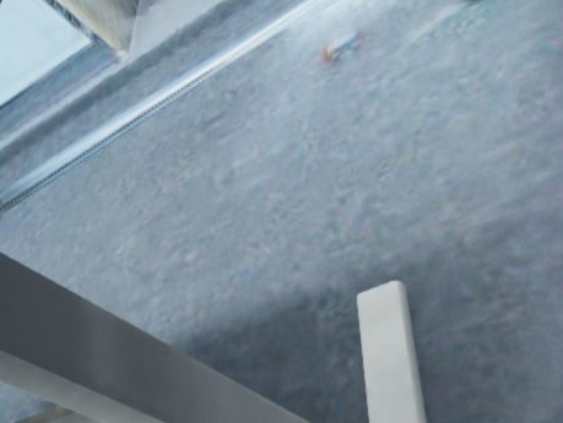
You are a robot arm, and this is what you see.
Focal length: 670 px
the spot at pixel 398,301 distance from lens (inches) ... 31.6
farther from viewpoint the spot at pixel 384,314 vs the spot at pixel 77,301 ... spot at pixel 384,314
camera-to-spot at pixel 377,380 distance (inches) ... 30.0
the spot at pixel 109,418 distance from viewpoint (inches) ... 16.0
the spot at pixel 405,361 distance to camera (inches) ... 29.7
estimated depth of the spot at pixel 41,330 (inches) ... 14.4
